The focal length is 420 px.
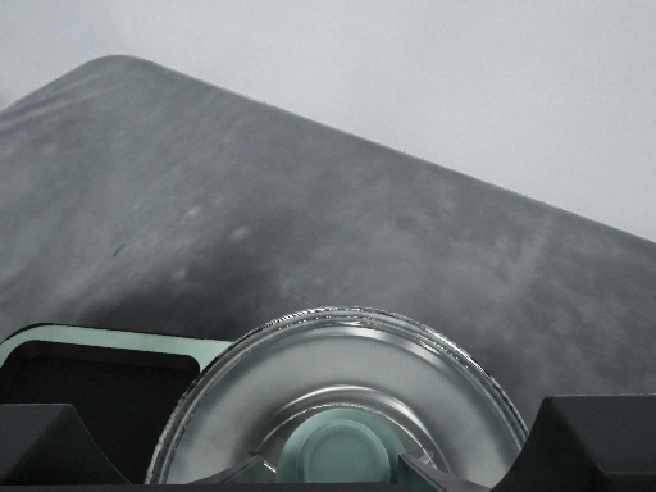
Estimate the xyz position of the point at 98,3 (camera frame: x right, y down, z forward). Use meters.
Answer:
(-0.340, -0.359, 0.625)

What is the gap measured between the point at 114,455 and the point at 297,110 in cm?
43.5

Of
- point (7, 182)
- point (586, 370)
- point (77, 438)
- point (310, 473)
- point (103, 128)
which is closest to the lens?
point (77, 438)

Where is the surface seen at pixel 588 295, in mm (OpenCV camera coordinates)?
(230, 43, 373)

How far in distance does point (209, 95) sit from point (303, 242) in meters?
0.292

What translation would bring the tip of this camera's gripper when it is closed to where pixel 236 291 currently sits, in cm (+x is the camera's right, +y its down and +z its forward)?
(-8.5, -3.5, 24.1)

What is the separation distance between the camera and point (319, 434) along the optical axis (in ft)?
0.447

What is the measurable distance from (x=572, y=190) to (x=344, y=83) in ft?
0.876

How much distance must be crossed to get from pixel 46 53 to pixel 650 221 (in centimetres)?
101.5

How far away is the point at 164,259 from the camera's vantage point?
16.32 inches

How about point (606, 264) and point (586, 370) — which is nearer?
point (586, 370)

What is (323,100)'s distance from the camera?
1.702 ft

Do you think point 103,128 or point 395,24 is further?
point 103,128

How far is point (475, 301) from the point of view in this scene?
374mm

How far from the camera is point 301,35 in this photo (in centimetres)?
46.8

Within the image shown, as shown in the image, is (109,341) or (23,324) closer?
(109,341)

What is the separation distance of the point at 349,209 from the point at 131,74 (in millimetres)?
413

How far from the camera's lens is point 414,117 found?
18.25 inches

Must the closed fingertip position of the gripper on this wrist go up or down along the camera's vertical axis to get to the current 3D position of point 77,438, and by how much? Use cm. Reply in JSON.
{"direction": "up", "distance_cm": 5.4}

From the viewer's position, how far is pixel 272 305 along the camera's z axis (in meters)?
0.379

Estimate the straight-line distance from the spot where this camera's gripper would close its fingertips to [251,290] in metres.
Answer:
0.254

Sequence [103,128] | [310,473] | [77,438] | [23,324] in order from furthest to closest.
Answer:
[103,128], [23,324], [310,473], [77,438]

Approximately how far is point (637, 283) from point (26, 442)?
45.4 centimetres

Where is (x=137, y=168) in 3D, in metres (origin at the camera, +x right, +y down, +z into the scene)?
(-0.223, -0.091, 0.496)

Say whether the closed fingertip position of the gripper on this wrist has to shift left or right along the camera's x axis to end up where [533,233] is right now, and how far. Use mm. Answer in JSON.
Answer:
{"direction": "right", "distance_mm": 201}

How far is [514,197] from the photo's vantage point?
1.461 feet

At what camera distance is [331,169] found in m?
0.482
